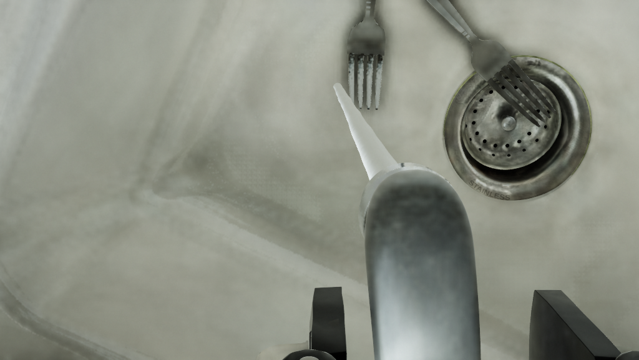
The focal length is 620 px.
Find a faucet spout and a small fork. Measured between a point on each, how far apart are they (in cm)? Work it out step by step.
Faucet spout: pixel (432, 237), depth: about 13.9 cm
Small fork: pixel (369, 37), depth: about 46.2 cm
Gap in the image plane: about 11.9 cm
Depth gap = 46.2 - 13.9 = 32.3 cm
Total distance = sqrt(gap in the image plane^2 + depth gap^2) = sqrt(11.9^2 + 32.3^2) = 34.4 cm
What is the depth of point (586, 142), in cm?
49.0
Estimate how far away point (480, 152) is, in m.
0.53
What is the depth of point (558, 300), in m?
0.15
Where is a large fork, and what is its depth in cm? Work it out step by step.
Pixel: (488, 55)
Edges: (474, 70), (502, 46)
Size in the image = sqrt((502 - 474)^2 + (70 - 46)^2) = 37 px
Real size: about 2.7 cm
Distance = focal length * real size / size in the image = 620 * 2.7 / 37 = 45.2 cm
